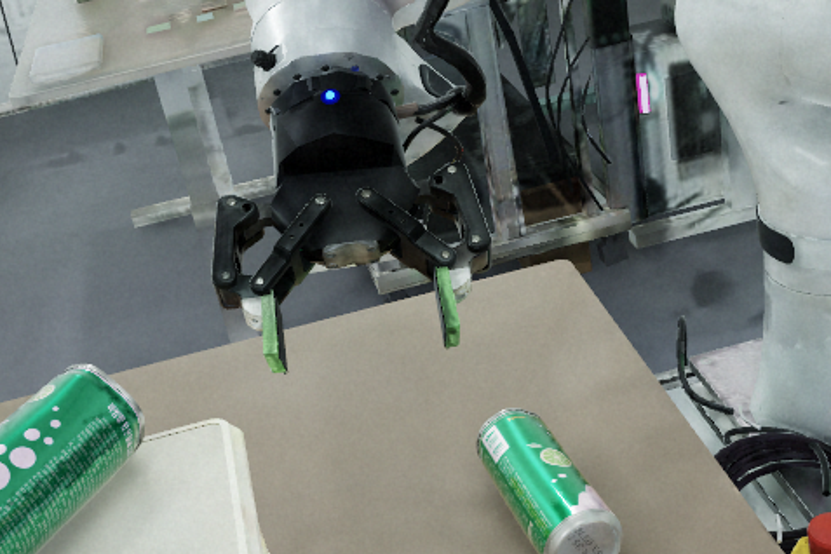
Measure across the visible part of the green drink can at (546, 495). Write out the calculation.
True size ≈ 5.1 cm
Edge pixels: (515, 519), (580, 471)
Size in the image = √((580 - 515)² + (519 - 471)²) = 81 px
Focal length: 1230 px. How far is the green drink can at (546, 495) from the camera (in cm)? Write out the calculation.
Distance from the camera = focal length · true size / size in the image = 1230 · 5.1 / 81 = 77.4 cm
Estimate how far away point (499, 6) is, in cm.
250.5
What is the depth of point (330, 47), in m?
0.693
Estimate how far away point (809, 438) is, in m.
0.981
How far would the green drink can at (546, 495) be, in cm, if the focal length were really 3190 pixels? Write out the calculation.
Distance from the camera = focal length · true size / size in the image = 3190 · 5.1 / 81 = 200.9 cm
